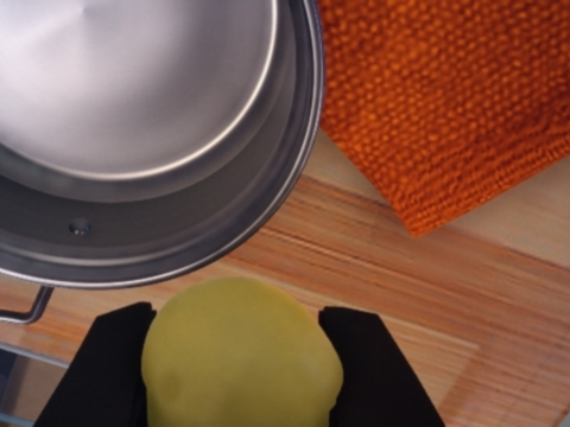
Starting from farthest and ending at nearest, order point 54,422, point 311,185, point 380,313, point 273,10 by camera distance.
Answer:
point 380,313 > point 311,185 > point 273,10 > point 54,422

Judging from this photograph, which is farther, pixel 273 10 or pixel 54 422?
pixel 273 10

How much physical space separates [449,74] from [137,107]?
0.07 metres

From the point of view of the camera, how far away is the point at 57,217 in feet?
0.56

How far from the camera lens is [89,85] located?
16.8cm

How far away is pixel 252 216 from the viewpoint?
0.15 meters

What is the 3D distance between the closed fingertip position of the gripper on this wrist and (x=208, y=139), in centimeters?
5.4

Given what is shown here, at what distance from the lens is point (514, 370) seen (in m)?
0.22

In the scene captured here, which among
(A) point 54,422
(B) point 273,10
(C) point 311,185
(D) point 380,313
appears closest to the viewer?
(A) point 54,422

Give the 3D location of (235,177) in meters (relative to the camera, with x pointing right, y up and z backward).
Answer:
(-0.010, 0.007, -0.162)

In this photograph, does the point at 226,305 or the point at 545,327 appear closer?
the point at 226,305

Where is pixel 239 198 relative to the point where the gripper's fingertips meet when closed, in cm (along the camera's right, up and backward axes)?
(-0.1, 2.9, -1.2)

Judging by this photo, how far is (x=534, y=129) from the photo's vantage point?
171mm

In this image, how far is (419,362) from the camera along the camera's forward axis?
0.709 feet

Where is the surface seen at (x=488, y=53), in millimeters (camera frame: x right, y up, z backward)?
(42, 33, -165)

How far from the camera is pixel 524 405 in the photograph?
225mm

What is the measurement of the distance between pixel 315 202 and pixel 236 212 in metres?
0.04

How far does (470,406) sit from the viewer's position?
225mm

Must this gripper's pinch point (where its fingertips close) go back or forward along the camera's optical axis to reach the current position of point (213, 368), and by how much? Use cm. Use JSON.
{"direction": "back", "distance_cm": 3.1}

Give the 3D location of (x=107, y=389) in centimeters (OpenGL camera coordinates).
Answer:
(-2.6, -2.6, -11.6)

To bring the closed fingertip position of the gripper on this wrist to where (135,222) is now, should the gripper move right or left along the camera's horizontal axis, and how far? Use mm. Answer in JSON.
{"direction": "left", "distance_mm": 25}

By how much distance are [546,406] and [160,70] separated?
5.63 inches

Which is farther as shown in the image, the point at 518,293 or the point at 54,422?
the point at 518,293

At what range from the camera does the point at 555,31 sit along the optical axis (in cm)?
16.3

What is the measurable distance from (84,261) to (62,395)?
0.171 feet

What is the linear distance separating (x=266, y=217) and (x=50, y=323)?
87mm
